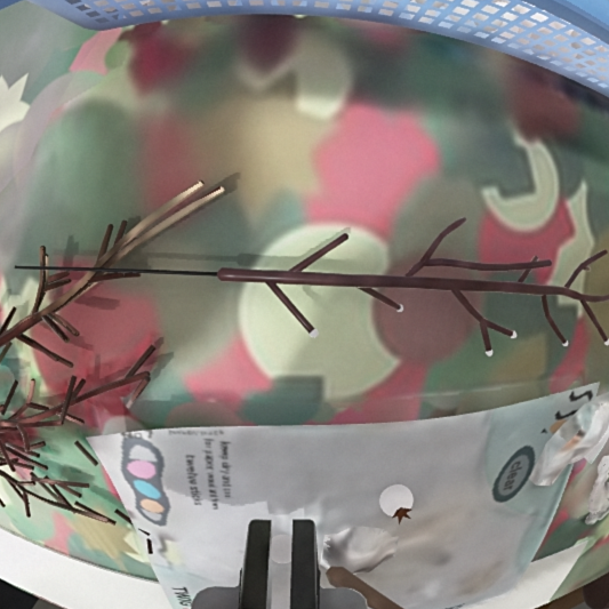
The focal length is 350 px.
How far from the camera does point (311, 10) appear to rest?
80 millimetres

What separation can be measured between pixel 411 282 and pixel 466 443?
6.5 cm

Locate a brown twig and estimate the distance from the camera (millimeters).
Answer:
(315,279), 97 millimeters

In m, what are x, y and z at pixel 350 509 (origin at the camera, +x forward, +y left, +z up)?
(0.117, -0.017, -0.077)

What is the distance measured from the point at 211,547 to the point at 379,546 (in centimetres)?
7.0

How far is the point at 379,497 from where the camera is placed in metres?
0.116

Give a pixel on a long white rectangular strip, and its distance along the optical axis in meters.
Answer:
[50, 581], 0.134 meters

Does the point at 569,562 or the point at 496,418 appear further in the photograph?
the point at 569,562

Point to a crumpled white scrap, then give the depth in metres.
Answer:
[570,446], 0.110 metres

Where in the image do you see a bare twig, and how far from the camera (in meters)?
(64,299), 0.093 meters

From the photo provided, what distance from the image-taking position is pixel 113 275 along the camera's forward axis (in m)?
0.095

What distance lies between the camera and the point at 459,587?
5.06 inches

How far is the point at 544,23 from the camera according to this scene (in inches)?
2.27

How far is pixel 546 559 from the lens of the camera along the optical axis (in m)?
0.138

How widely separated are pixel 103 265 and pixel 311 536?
10.1 centimetres

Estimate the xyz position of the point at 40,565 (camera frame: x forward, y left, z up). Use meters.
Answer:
(0.131, 0.160, -0.163)

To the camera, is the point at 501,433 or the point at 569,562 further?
the point at 569,562

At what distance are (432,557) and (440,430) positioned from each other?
79 millimetres

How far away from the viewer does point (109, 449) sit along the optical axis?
0.100m

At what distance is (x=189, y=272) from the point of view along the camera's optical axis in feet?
0.312
